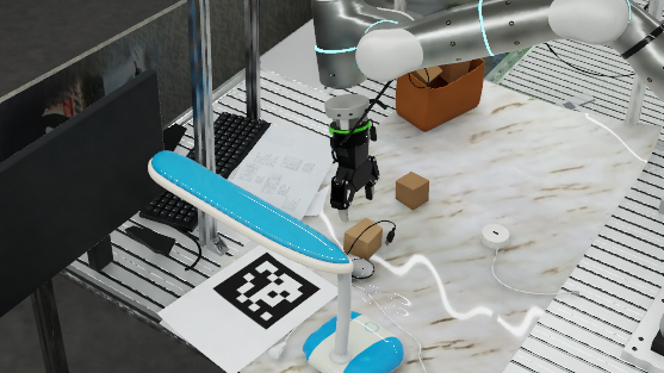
What's the length of the vector from the white round docking station at (489, 237) to the white paper at (266, 286)? No need to be exact.

Best guess: 0.5 metres.

How far away does the white round docking station at (489, 237) sit from the point where this was shot? No need to be exact.

Around 2.2 metres.

